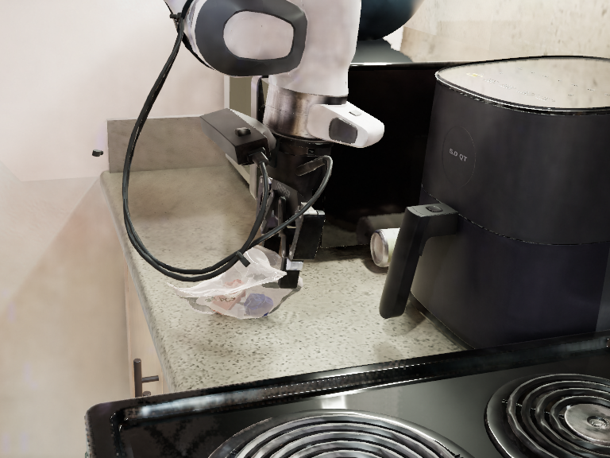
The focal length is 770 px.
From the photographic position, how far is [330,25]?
778mm

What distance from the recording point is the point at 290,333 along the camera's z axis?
0.902m

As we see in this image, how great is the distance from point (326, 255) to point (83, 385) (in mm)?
756

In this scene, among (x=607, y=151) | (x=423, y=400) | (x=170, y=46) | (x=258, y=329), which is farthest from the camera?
(x=170, y=46)

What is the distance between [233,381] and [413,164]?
0.440m

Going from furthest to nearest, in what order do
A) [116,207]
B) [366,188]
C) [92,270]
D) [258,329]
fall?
[92,270] → [116,207] → [366,188] → [258,329]

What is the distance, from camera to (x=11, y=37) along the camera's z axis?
1319 millimetres

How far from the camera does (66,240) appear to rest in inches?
58.40

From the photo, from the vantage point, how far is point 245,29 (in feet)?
2.451

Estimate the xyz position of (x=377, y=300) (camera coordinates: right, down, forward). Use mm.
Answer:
(93, 92, 991)

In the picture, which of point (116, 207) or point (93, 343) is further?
point (93, 343)

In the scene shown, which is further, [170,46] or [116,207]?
[170,46]

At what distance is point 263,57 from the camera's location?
0.760 metres

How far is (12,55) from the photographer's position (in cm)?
132.9

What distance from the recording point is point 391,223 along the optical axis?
43.63 inches

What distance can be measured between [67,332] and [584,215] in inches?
43.89

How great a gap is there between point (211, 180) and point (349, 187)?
1.422 ft

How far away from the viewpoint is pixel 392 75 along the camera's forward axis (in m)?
1.027

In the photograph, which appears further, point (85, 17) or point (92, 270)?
point (92, 270)

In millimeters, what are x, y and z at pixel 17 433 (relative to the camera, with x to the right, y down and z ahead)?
(-603, 429, 1600)

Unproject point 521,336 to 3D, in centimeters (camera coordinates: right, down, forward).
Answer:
(22.8, 11.3, 81.6)

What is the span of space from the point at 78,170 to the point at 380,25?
2.100 ft

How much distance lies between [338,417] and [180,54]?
959 mm
